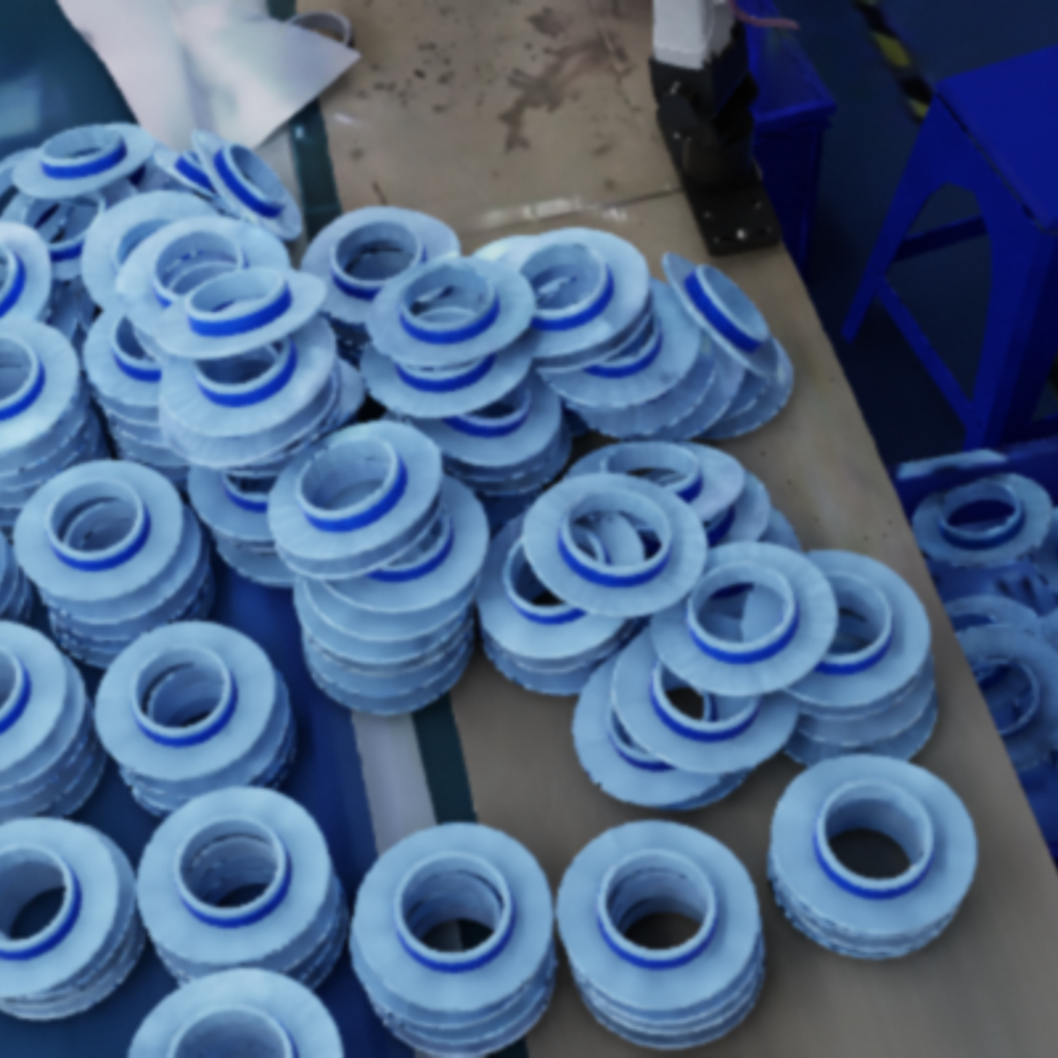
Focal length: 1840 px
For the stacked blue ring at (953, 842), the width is 0.13 m.
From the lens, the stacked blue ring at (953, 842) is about 1.24 m away.
